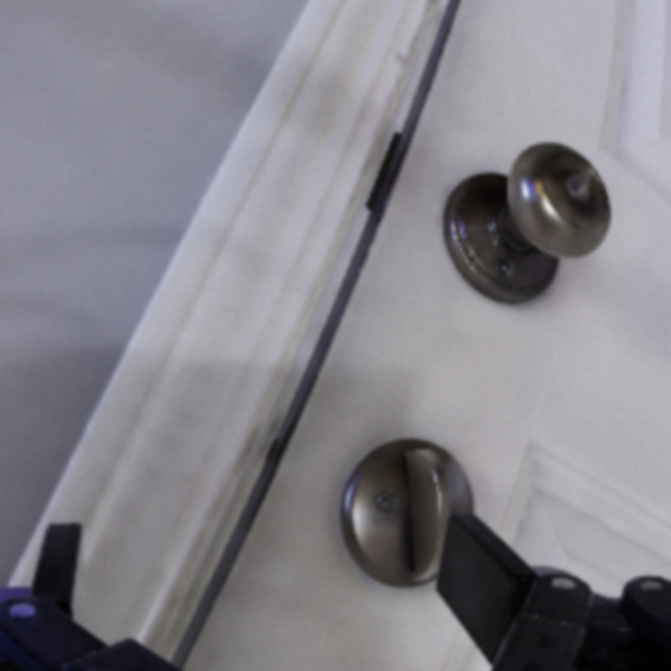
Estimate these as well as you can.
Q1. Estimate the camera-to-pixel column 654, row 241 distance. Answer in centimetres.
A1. I'd estimate 37.9 cm.

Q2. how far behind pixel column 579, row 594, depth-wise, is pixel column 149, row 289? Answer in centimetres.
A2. Close to 14.0 cm.

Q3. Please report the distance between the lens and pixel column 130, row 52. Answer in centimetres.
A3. That's 28.3 cm.

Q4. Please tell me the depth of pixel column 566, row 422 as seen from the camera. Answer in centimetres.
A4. About 32.8 cm from the camera.

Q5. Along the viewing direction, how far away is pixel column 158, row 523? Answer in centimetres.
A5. About 23.6 cm.

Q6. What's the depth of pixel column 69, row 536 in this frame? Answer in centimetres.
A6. Estimated at 13.2 cm.

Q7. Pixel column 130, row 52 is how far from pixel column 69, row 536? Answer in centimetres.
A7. Around 23.0 cm.

